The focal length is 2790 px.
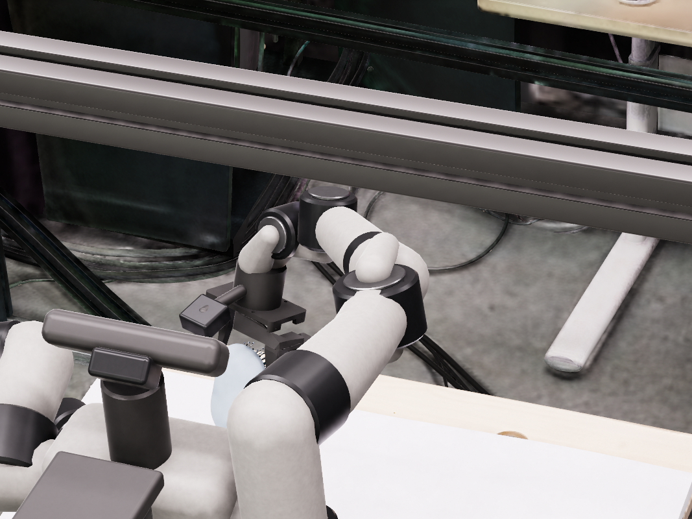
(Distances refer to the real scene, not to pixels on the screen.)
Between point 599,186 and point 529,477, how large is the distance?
201.5 cm

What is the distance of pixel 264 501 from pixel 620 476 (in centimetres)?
96.0

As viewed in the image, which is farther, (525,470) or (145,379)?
(525,470)

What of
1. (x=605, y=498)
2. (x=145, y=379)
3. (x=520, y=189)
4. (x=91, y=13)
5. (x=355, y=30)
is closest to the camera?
(x=520, y=189)

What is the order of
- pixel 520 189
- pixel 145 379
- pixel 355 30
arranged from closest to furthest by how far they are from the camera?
pixel 520 189 < pixel 145 379 < pixel 355 30

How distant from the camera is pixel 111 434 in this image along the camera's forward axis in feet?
8.620

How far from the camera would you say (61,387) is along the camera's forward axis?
2773 millimetres

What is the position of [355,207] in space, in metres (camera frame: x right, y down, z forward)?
(0.010, -0.056, 3.051)

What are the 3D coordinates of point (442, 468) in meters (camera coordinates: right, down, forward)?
(0.120, 0.261, 3.474)

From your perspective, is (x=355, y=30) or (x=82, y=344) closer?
(x=82, y=344)

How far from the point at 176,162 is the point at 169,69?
322.6 centimetres

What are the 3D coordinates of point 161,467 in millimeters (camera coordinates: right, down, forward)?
(-175, 197, 2645)

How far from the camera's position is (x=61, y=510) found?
254.0cm

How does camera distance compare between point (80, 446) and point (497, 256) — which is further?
point (497, 256)

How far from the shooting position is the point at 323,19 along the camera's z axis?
4152 millimetres

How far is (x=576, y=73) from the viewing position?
4.021 m

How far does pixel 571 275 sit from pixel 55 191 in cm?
91.8

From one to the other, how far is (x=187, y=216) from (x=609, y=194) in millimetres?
3390

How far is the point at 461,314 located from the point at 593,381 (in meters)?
0.288

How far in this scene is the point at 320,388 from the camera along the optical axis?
8.481 ft

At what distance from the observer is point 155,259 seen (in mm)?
4945

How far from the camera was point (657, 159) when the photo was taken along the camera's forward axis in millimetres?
1468

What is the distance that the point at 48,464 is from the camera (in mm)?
2595
